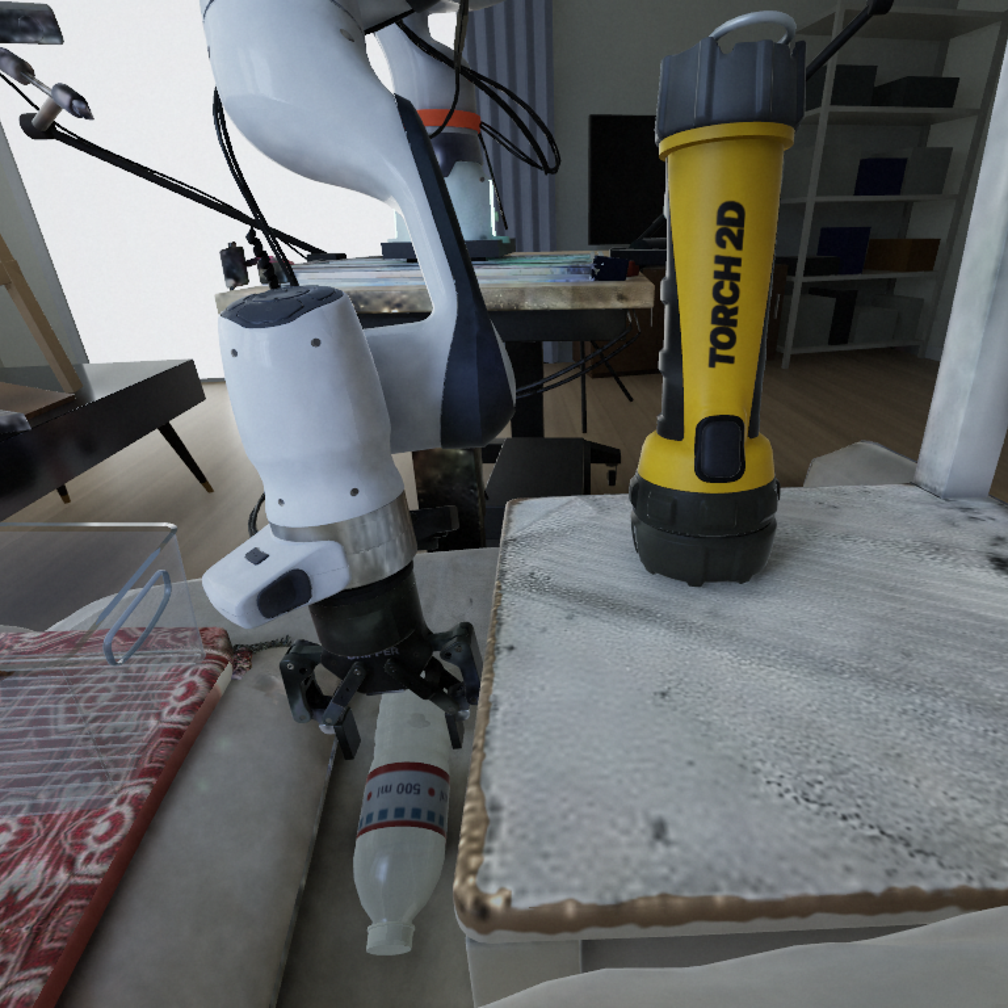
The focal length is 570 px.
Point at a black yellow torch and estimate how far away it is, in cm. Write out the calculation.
Location: (687, 479)
Edges: (701, 586), (719, 124)
Size in the image = sqrt((719 - 701)^2 + (586 - 124)^2) = 462 px
True size: about 17.4 cm
Distance = focal length * true size / size in the image = 570 * 17.4 / 462 = 21.5 cm
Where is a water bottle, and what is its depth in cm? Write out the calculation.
Location: (403, 813)
Edges: (362, 802), (447, 814)
Size in the image = sqrt((447 - 362)^2 + (814 - 802)^2) = 86 px
True size: about 6.3 cm
Distance = focal length * true size / size in the image = 570 * 6.3 / 86 = 41.8 cm
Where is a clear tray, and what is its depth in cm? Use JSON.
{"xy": [45, 628], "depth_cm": 44.9}
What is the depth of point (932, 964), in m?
0.081
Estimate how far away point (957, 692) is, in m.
0.183
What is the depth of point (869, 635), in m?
0.213
